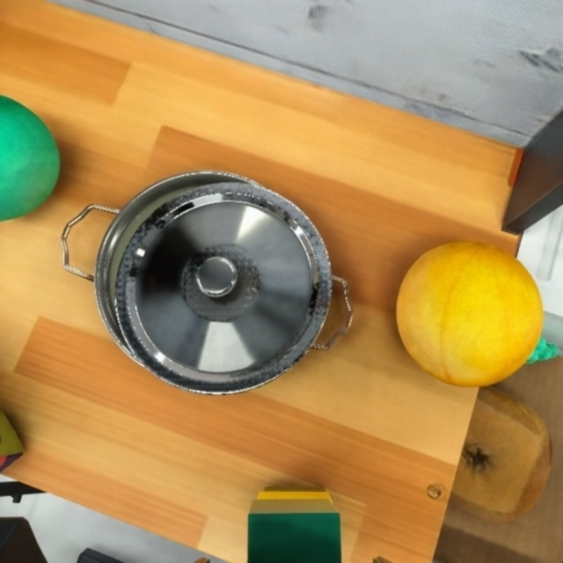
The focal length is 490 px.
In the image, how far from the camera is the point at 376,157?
26.6cm

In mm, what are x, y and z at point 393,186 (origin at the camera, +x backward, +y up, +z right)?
(-263, 52, 61)

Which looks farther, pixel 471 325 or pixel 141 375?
pixel 141 375

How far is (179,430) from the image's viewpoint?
0.239 m

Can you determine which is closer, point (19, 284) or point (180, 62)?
point (19, 284)

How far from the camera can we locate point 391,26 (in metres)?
0.217

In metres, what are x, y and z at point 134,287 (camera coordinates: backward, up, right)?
(-0.225, -0.003, -0.068)

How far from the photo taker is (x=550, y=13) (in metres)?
0.184

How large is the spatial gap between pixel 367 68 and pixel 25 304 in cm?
21.4

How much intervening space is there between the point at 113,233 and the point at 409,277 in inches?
5.47

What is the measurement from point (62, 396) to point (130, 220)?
0.094 meters

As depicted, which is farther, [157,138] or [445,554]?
[445,554]

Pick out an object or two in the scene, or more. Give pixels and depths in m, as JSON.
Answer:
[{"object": "yellow ball", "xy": [449, 319], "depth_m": 0.196}, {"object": "steel lid", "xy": [259, 283], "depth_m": 0.217}]

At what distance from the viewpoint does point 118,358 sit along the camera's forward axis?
0.246 metres

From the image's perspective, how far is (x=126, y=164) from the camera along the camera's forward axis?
0.267m

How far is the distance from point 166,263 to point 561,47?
0.622 ft

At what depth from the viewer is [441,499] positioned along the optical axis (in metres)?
0.232

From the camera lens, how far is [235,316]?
0.214 m
